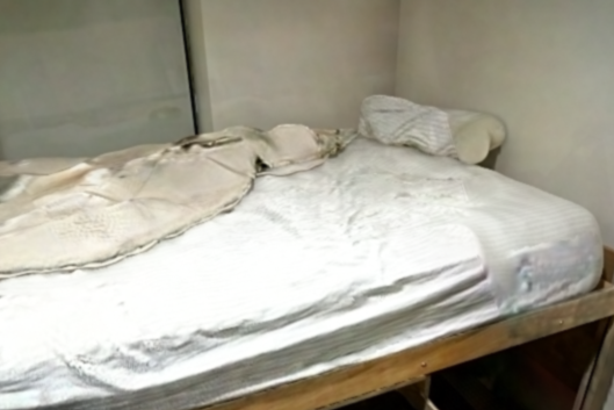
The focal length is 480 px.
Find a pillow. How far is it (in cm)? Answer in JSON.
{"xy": [398, 115], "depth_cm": 220.7}
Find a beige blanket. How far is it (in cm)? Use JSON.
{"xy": [1, 241], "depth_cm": 123.6}
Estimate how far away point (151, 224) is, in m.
1.351
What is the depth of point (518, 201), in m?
1.608
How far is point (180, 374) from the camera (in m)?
1.031
